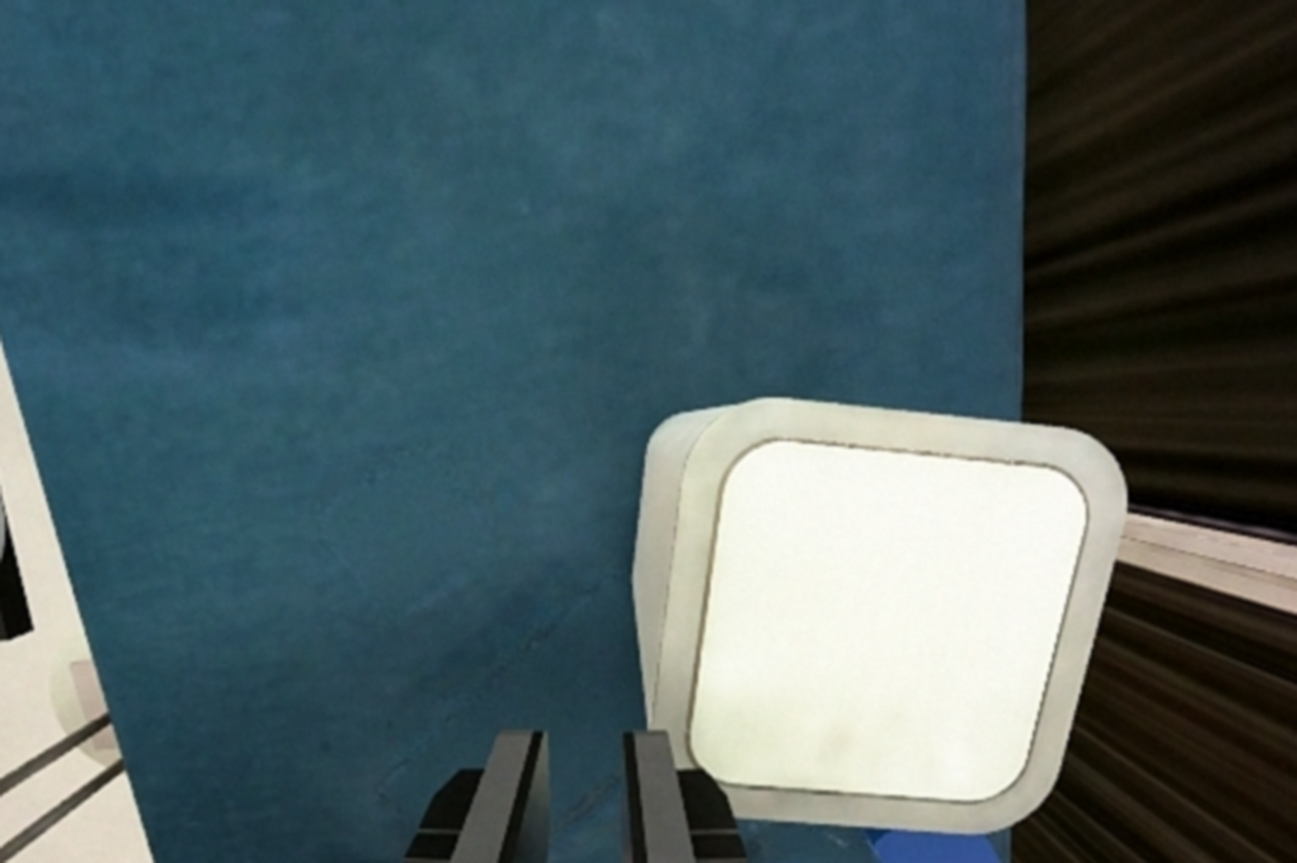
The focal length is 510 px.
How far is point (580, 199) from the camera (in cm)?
29.4
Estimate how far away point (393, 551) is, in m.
0.323
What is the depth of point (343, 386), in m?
0.306
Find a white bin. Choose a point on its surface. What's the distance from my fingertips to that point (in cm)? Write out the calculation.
Where the fingertips would meet: pixel (582, 819), depth ≈ 7.3 cm
White bin: pixel (808, 643), depth ≈ 16.2 cm
Ahead = object depth - fingertip depth = 16.2 - 7.3 = 8.9 cm
Right of the fingertips ≈ 6.7 cm
Down from the fingertips ≈ 0.3 cm
Distance = √(ahead² + right² + down²) = √(8.9² + 6.7² + 0.3²) = 11.1 cm
